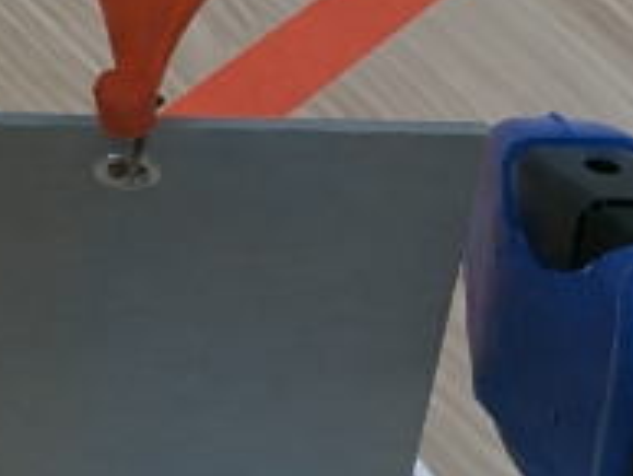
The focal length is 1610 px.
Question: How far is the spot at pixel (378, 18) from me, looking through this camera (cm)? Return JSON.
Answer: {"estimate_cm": 38.0}

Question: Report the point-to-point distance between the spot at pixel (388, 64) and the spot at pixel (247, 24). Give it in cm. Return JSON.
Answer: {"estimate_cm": 3.5}

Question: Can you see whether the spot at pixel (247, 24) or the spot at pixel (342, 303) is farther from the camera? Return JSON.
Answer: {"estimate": "spot at pixel (247, 24)"}

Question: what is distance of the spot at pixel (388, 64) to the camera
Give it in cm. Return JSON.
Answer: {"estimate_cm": 37.5}

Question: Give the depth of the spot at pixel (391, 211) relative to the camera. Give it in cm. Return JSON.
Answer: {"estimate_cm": 10.3}

